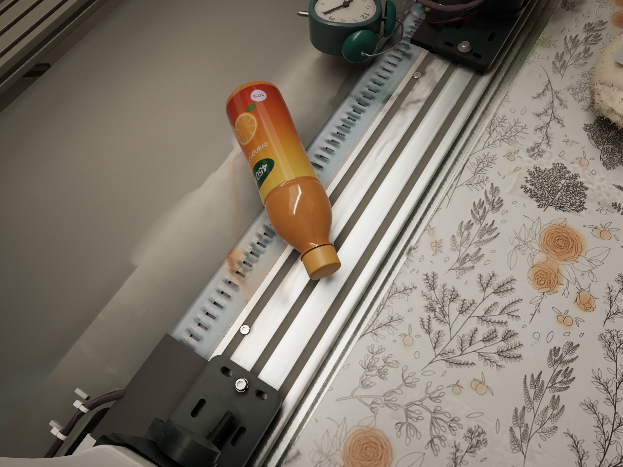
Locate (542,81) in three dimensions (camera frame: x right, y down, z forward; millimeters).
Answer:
(261, -171, 523)

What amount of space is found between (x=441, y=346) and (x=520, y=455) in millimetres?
100

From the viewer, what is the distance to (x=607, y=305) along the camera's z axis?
1.352ft

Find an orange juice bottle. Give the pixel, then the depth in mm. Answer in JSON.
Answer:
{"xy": [249, 109], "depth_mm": 447}

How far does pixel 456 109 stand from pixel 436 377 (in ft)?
0.962

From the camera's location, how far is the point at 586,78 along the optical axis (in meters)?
0.523

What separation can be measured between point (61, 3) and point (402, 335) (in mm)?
619

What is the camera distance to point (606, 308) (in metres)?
0.411

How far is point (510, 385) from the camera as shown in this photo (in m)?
0.387

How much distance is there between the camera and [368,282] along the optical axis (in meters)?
0.434

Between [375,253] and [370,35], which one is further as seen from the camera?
[370,35]

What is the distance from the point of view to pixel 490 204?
460 millimetres

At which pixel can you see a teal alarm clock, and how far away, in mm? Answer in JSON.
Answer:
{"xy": [342, 20], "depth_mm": 521}

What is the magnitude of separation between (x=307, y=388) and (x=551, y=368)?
20.7cm

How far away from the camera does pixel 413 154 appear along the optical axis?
0.492m

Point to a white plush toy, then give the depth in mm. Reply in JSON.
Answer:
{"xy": [600, 82], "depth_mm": 448}

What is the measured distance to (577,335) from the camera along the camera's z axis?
402 mm

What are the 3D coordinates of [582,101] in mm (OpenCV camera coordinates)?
(297, -145, 509)

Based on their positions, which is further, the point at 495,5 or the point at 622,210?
the point at 495,5

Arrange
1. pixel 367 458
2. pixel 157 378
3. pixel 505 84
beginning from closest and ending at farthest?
pixel 367 458 → pixel 157 378 → pixel 505 84
